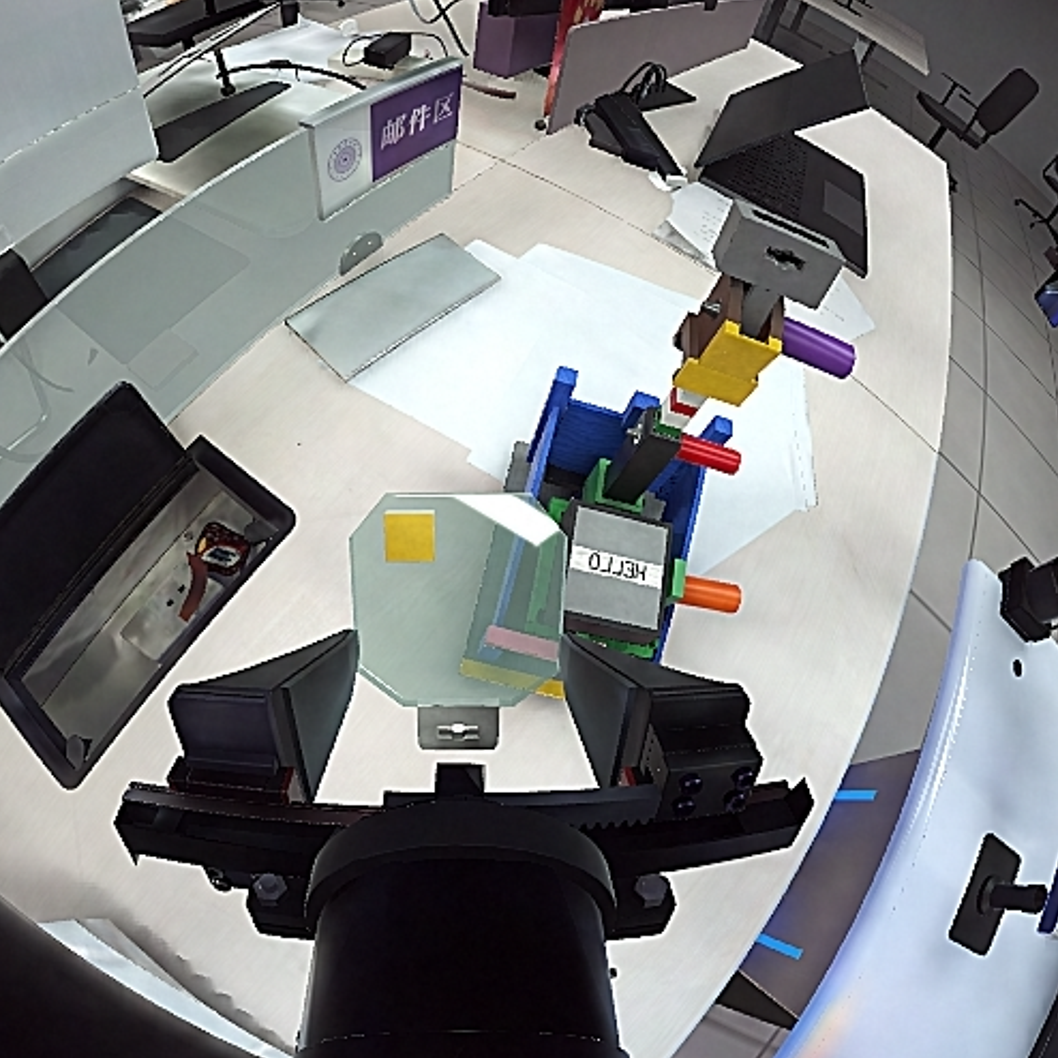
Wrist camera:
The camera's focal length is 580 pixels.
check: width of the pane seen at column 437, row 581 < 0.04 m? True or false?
False.
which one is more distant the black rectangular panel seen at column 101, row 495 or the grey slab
The grey slab.
